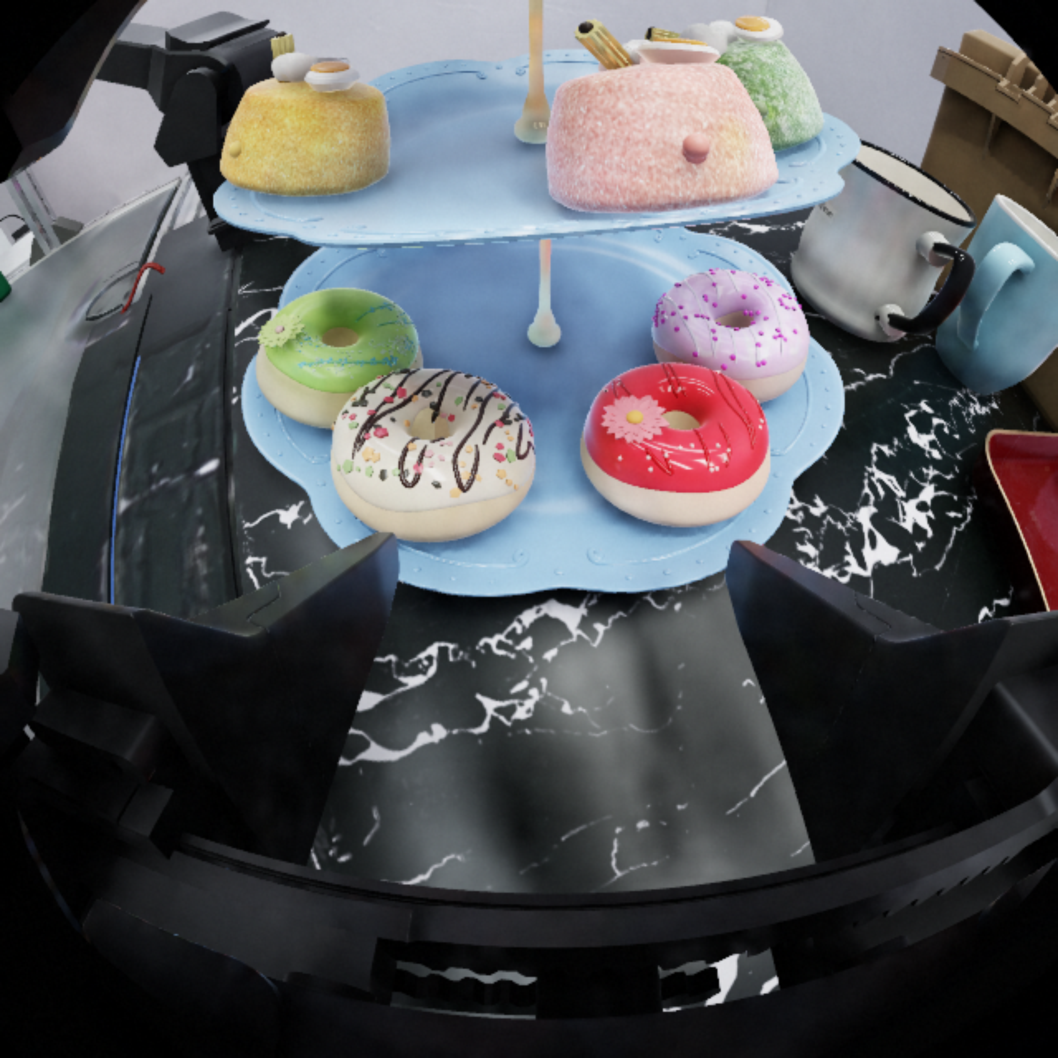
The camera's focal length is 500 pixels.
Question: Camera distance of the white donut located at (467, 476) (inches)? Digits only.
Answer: 5.5

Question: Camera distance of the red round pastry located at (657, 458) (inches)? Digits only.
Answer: 5.7

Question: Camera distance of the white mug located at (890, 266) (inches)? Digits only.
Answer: 7.3

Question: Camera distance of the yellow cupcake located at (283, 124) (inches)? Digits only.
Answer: 3.6

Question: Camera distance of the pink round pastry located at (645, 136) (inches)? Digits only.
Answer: 2.9

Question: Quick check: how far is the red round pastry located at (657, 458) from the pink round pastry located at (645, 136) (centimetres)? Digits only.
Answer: 9.1

